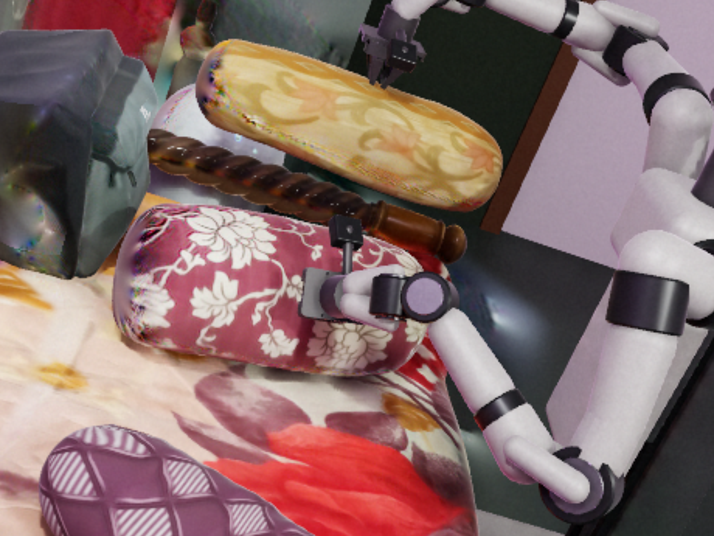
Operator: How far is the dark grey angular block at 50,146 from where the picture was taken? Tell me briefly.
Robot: Its depth is about 1.47 meters.
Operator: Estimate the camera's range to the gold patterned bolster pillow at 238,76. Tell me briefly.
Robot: I'd estimate 1.64 meters.
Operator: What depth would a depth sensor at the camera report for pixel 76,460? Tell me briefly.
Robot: Roughly 1.11 meters.
